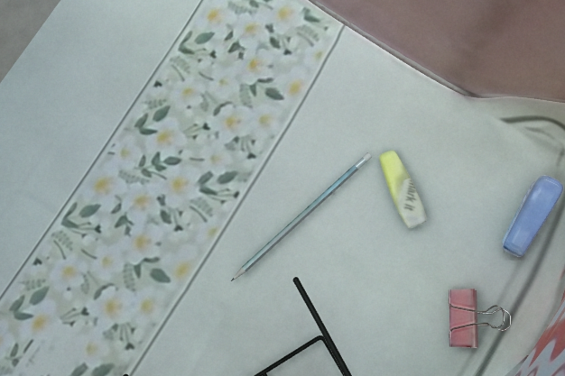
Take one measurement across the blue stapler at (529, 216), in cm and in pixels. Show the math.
Physical size ~ 8.3 cm
Opposite edges: (508, 252), (553, 178)
Size in the image = sqrt((553 - 508)**2 + (252 - 178)**2) = 87 px
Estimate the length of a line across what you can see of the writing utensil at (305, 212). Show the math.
Physical size ~ 19.1 cm
Opposite edges: (231, 281), (369, 154)
Size in the image = sqrt((369 - 231)**2 + (281 - 154)**2) = 188 px
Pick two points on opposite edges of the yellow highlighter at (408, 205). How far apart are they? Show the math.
Physical size ~ 4.8 cm
Opposite edges: (399, 182), (417, 225)
Size in the image = sqrt((417 - 399)**2 + (225 - 182)**2) = 47 px
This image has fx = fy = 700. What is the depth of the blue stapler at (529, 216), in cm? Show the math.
Distance from the camera = focal length * physical size / size in the image = 700 * 8.3 / 87 = 66.8 cm
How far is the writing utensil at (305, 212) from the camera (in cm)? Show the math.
Distance from the camera = focal length * physical size / size in the image = 700 * 19.1 / 188 = 71.1 cm
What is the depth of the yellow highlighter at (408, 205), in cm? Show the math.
Distance from the camera = focal length * physical size / size in the image = 700 * 4.8 / 47 = 71.5 cm
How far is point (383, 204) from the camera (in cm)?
72.3
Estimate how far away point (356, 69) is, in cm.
75.9
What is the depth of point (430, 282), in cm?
69.7
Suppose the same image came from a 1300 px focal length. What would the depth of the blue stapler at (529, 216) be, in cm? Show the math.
Distance from the camera = focal length * physical size / size in the image = 1300 * 8.3 / 87 = 124.0 cm
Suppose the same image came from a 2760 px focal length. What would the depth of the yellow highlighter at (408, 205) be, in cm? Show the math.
Distance from the camera = focal length * physical size / size in the image = 2760 * 4.8 / 47 = 281.9 cm
